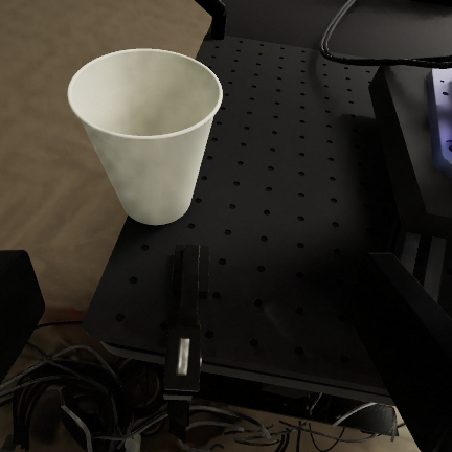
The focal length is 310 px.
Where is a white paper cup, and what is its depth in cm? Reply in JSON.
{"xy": [128, 108], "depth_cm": 23.6}
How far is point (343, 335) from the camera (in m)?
0.216
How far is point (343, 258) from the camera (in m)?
0.252
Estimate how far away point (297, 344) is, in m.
0.209
